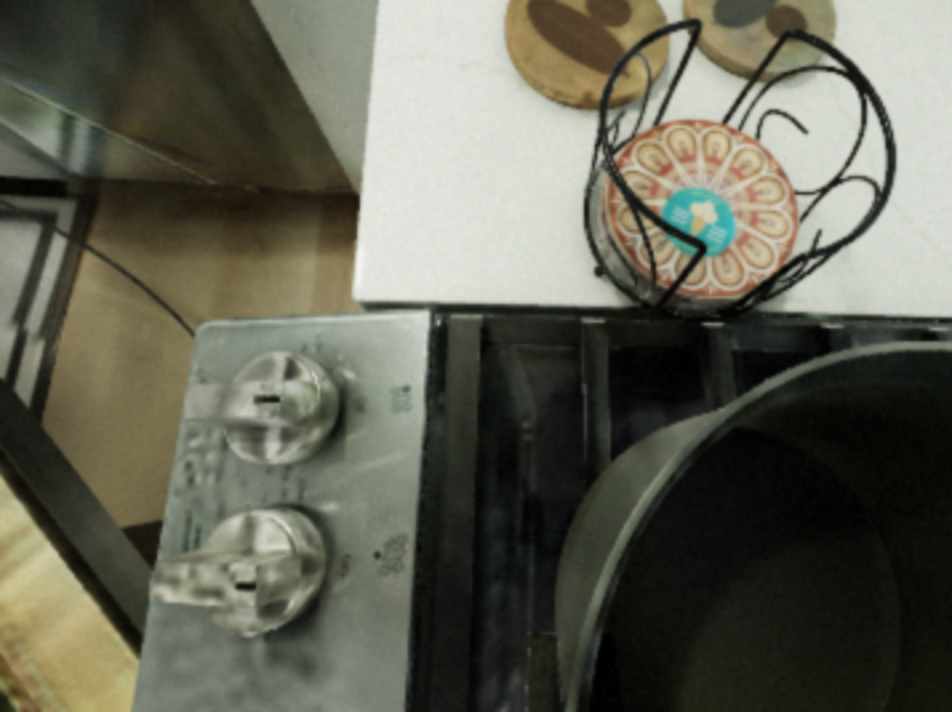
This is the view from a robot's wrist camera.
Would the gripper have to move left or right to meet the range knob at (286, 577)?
left
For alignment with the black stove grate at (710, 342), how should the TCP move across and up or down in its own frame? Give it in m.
right by 0.072, up by 0.046
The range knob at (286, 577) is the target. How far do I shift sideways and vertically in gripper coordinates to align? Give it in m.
left by 0.111, down by 0.035
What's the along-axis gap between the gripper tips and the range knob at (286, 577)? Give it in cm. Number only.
6.4
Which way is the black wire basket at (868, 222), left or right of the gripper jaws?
right
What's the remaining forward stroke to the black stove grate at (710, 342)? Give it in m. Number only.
0.126
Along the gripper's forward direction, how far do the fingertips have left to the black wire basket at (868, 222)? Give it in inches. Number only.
4.0
